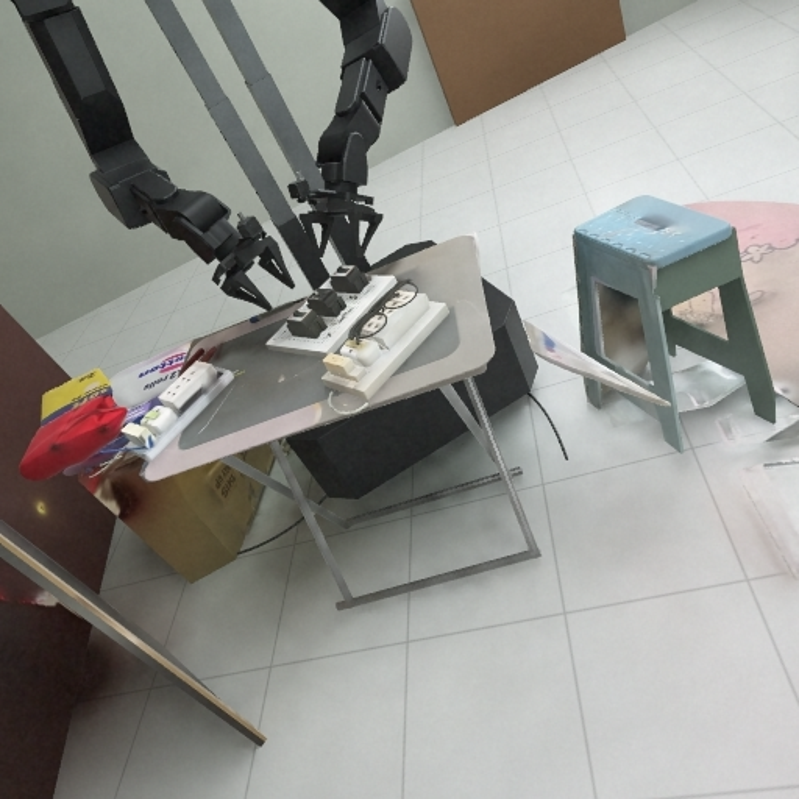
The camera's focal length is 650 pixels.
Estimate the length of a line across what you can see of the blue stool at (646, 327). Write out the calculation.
Physical size ≈ 34.5 cm
Opposite edges: (580, 344), (750, 303)
Size in the image = √((750 − 580)² + (344 − 303)²) = 175 px
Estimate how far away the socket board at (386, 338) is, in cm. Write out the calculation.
Physical size ≈ 19.7 cm
Opposite edges: (335, 389), (427, 298)
Size in the image = √((427 − 335)² + (389 − 298)²) = 129 px
Distance = focal length × physical size ÷ size in the image = 650 × 19.7 ÷ 129 = 99.3 cm
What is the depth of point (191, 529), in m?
1.54
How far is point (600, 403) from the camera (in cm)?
146.5
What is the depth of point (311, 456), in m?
1.46
